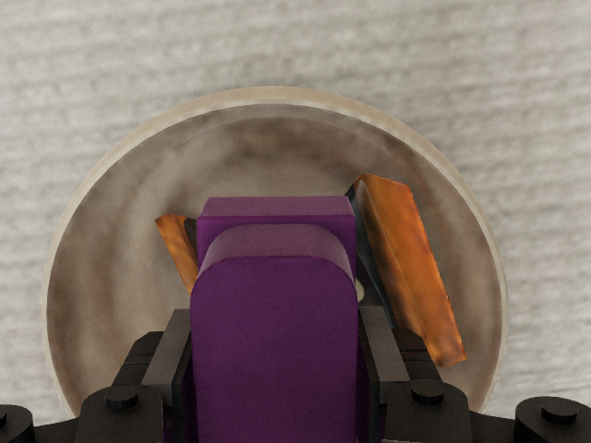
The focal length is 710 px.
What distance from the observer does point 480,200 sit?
0.221 m

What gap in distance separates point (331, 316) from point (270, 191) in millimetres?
100

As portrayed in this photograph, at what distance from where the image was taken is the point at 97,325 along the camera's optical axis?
0.192m

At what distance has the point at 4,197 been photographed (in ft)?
0.725

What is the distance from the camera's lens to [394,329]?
0.146 m

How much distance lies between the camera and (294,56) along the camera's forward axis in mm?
210

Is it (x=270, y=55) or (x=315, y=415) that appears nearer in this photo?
(x=315, y=415)

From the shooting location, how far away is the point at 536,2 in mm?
205

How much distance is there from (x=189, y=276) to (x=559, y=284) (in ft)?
0.385

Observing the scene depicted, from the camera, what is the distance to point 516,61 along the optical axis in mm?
210

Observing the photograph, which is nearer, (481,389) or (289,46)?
(481,389)

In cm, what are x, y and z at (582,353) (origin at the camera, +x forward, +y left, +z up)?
(23.4, -9.5, -4.4)

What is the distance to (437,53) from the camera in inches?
8.24

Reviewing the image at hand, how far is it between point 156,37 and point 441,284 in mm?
109

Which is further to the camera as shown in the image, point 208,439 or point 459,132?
point 459,132

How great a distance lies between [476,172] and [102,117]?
0.378 feet

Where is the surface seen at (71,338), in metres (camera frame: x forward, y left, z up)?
(0.183, 0.058, -0.030)
